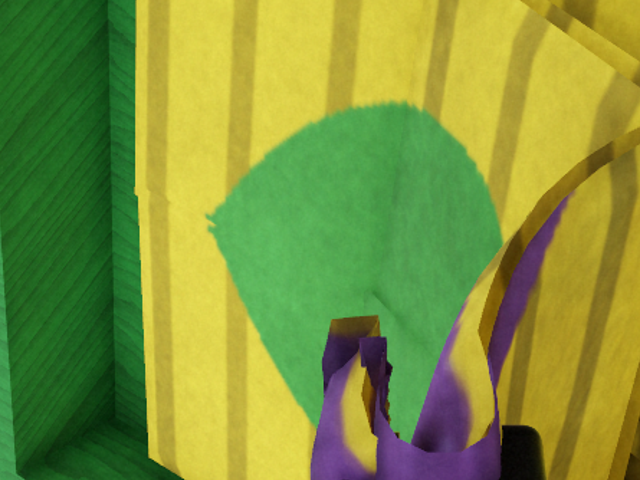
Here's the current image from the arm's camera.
Which of these two is further from the camera: the spot at column 481, row 347, the spot at column 6, row 135?
1. the spot at column 481, row 347
2. the spot at column 6, row 135
2

Which of these two is further from the camera: the spot at column 284, row 227, the spot at column 634, row 288?
1. the spot at column 634, row 288
2. the spot at column 284, row 227
2

Which of these two is further from the camera: the spot at column 48, row 354, the spot at column 422, row 301?
1. the spot at column 422, row 301
2. the spot at column 48, row 354
2

Please tell me the depth of the spot at column 291, row 33 as seen from the camera.
1. 17.9 centimeters
2. 11.5 centimeters
3. 27.9 centimeters
3

